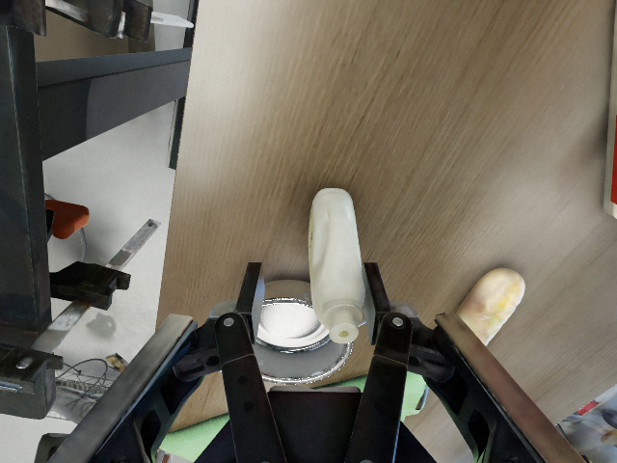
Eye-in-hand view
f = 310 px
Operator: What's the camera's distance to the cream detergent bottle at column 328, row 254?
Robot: Around 6.0 inches.
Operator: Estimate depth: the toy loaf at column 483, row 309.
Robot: Around 9.2 inches.
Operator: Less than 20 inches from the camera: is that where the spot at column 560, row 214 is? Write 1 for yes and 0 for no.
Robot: 1
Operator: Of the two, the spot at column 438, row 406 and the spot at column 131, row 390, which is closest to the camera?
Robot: The spot at column 131, row 390.
